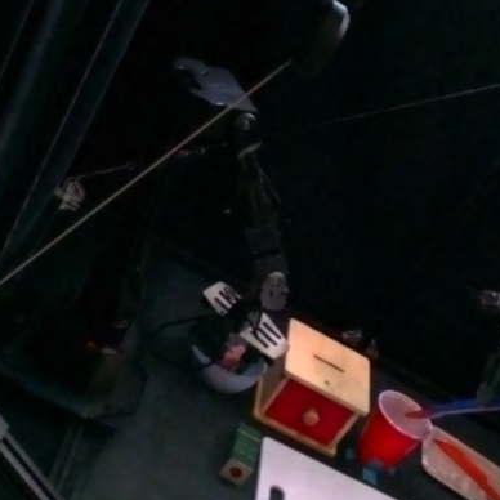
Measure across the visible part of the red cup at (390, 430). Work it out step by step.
True size ≈ 13.2 cm
Opposite edges: (360, 463), (416, 404)
Size in the image = √((416 - 360)² + (463 - 404)²) = 81 px
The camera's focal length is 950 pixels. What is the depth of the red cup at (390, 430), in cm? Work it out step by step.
Depth = focal length · true size / size in the image = 950 · 13.2 / 81 = 154.8 cm
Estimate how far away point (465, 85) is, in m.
1.495
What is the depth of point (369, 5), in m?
1.436
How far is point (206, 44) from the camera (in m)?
1.485
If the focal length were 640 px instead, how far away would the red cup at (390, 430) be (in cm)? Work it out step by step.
Depth = focal length · true size / size in the image = 640 · 13.2 / 81 = 104.3 cm
